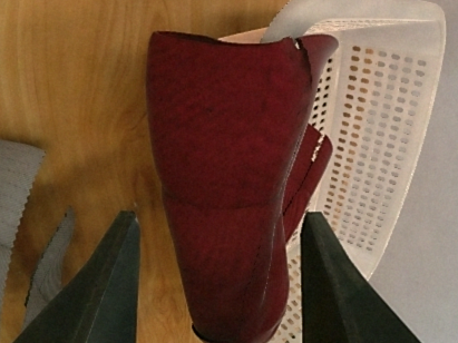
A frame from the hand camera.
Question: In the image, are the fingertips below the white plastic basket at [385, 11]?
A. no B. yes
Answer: B

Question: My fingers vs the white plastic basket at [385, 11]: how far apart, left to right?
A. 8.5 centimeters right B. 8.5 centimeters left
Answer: A

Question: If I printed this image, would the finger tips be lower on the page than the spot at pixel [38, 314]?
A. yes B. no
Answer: B

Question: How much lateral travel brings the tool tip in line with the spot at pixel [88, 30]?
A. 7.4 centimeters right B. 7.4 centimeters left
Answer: B

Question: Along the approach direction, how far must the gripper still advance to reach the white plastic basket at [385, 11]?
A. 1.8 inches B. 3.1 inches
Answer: B

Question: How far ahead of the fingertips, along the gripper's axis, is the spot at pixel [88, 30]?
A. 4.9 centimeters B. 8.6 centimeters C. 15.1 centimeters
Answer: B

